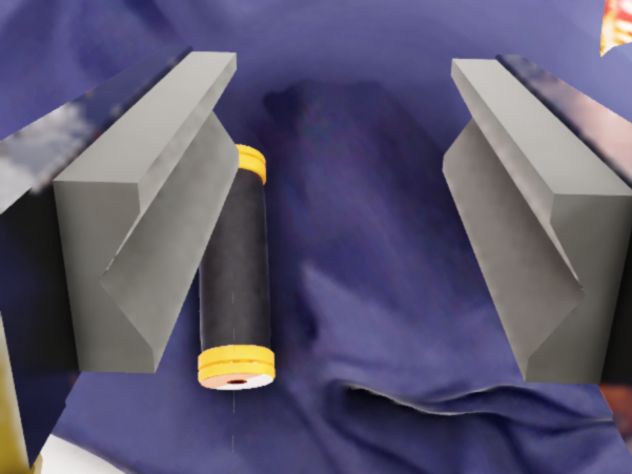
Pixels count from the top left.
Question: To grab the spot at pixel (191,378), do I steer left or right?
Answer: Left.

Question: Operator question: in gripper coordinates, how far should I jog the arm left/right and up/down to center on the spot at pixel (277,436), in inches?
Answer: Left: 0.6 in, down: 3.4 in.

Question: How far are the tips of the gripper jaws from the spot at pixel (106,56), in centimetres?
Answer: 8.8 cm.

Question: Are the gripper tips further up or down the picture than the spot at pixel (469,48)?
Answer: Down.

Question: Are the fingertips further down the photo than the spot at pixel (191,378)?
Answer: No.

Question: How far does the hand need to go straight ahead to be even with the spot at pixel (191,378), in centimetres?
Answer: 2.3 cm.

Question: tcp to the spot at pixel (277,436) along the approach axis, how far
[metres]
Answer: 0.018 m.

